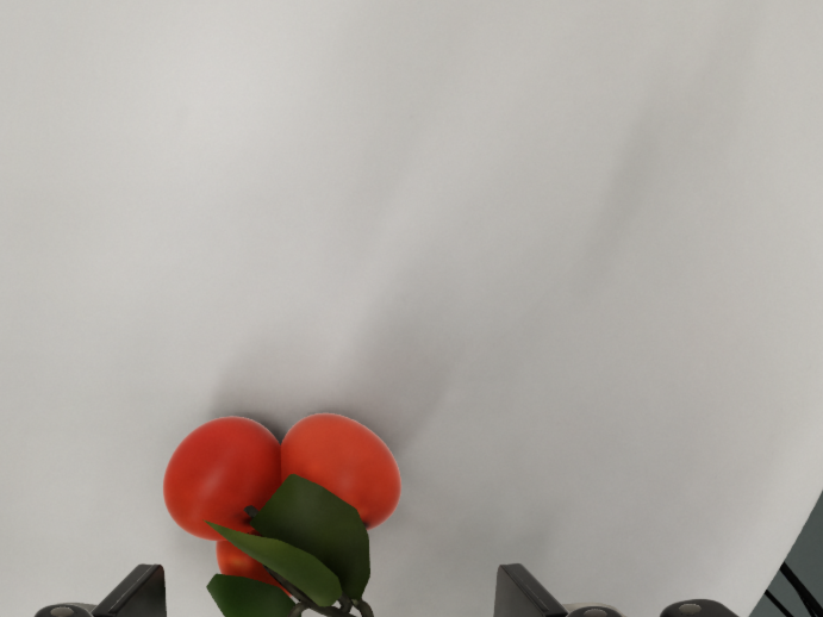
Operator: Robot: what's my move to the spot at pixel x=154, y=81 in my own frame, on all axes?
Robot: Left: 62 mm; up: 159 mm; forward: 26 mm
